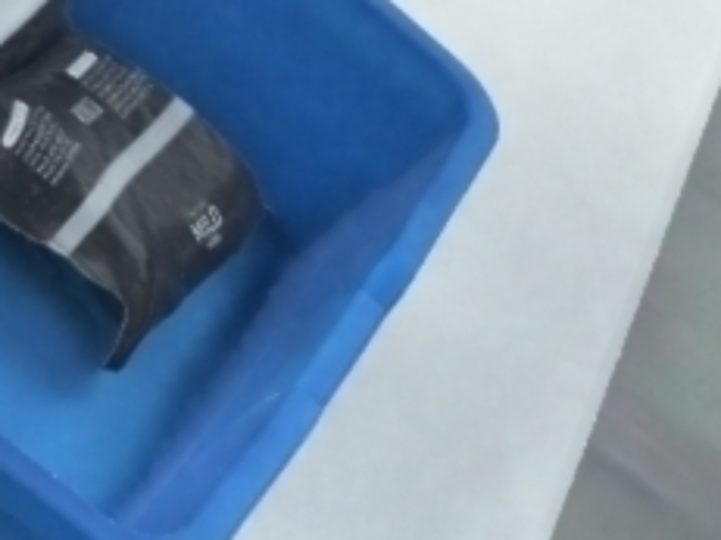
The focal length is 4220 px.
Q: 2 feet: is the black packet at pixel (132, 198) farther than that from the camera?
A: yes
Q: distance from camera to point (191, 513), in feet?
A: 3.5 feet
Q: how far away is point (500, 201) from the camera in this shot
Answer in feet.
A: 4.7 feet
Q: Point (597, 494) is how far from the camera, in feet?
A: 9.2 feet
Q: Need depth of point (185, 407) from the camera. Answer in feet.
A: 4.1 feet
